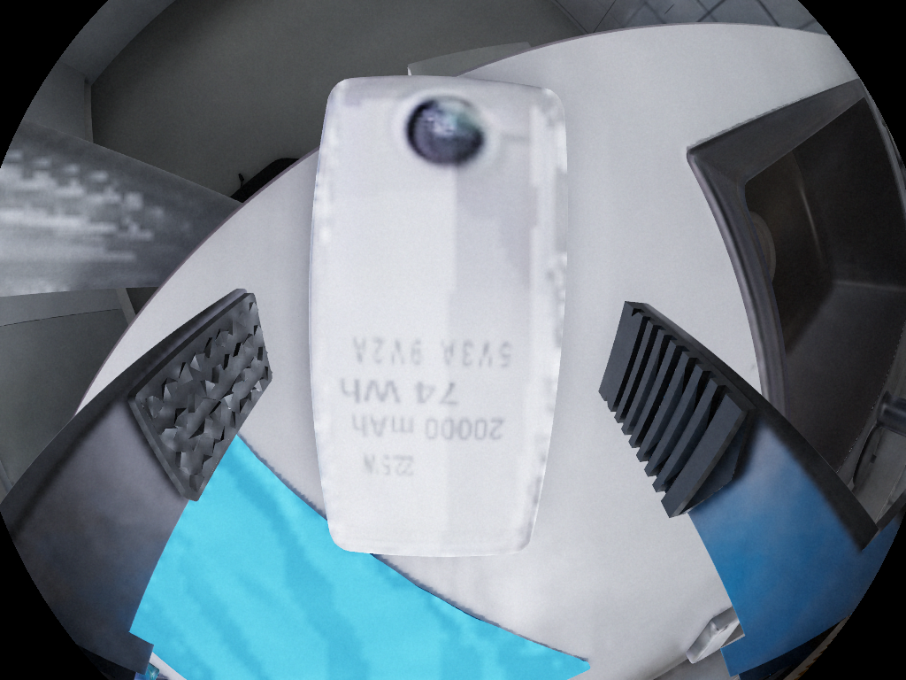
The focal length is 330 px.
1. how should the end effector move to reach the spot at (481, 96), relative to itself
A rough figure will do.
0 inches to the right / 2 inches up / 1 inch forward
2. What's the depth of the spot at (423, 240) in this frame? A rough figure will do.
Approximately 3 inches
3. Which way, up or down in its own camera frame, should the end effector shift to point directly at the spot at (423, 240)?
Up
